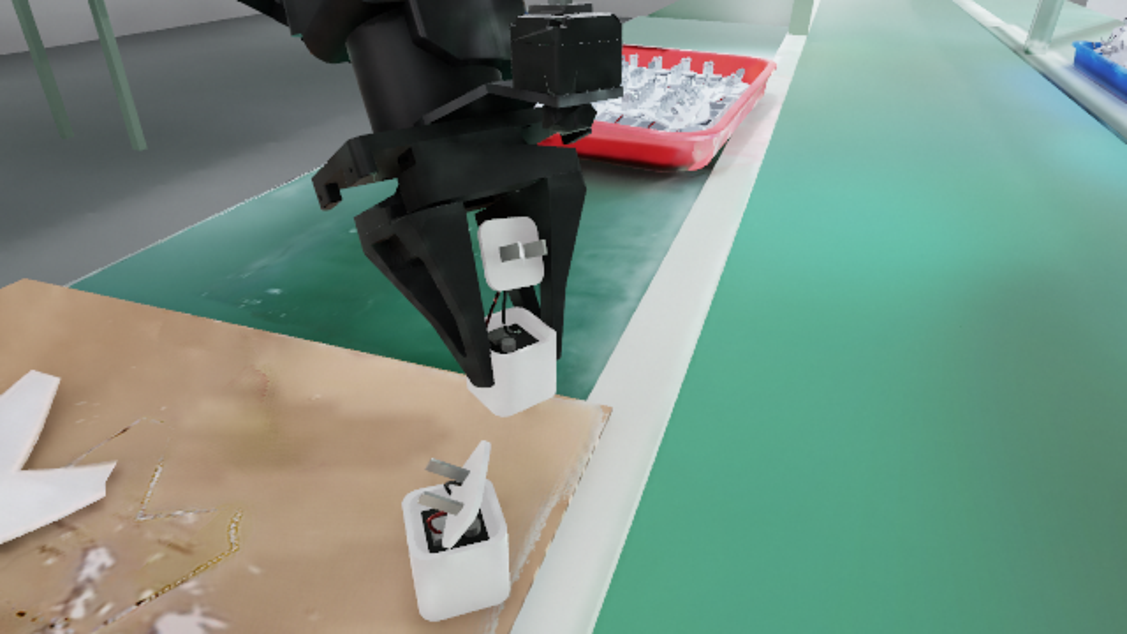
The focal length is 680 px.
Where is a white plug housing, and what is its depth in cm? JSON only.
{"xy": [527, 361], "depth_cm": 27.8}
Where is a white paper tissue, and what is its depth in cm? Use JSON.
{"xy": [30, 411], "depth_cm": 31.1}
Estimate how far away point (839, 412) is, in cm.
35.0
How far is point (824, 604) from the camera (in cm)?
25.2
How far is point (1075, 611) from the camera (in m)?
0.252
